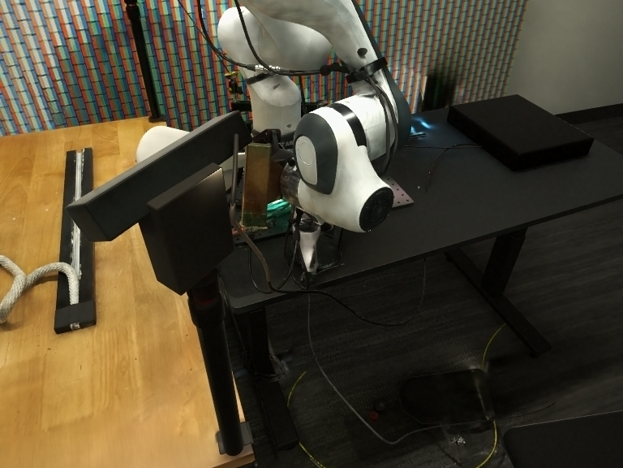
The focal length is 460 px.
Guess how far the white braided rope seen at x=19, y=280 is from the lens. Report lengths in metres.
0.9

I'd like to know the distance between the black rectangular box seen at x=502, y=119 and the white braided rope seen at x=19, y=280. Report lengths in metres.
1.3

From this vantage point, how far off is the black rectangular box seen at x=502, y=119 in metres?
1.4

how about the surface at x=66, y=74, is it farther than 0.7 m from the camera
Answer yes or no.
Yes.

